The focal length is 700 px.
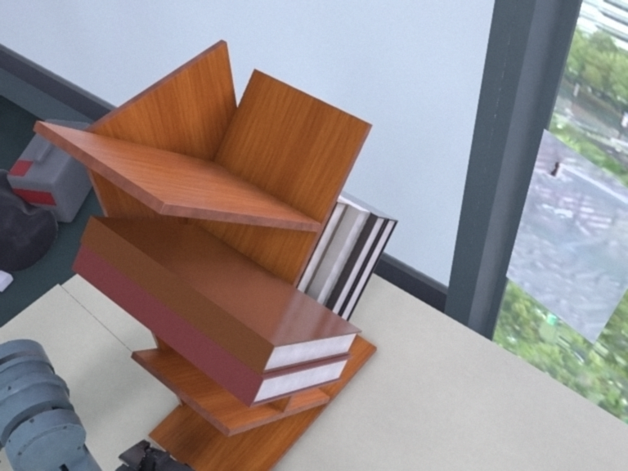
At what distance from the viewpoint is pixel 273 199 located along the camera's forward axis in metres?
0.718

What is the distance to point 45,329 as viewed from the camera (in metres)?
1.088

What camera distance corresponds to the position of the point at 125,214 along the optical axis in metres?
0.702

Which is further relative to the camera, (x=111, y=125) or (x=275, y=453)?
(x=275, y=453)

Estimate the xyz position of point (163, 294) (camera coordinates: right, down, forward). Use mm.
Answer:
(-127, 50, 590)

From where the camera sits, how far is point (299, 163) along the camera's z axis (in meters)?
0.720

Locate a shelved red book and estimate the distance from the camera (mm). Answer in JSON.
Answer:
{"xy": [204, 356], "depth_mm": 567}

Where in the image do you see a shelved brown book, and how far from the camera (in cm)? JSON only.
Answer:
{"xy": [249, 304], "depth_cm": 59.9}

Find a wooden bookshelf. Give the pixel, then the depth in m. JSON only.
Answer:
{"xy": [212, 157], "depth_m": 0.769}

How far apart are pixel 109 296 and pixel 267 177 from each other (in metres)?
0.211

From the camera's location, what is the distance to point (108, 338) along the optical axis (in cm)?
107.2

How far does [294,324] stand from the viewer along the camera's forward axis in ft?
1.981

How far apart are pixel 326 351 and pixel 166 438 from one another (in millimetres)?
416

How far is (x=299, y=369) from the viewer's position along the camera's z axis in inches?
23.16

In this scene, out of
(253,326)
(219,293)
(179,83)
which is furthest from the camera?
(179,83)

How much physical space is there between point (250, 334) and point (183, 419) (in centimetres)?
47.4

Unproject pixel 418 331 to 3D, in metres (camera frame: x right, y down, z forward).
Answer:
(0.157, 0.145, 1.055)

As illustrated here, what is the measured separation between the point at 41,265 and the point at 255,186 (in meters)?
1.709

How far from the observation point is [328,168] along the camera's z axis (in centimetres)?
70.3

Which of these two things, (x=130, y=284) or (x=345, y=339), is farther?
(x=345, y=339)
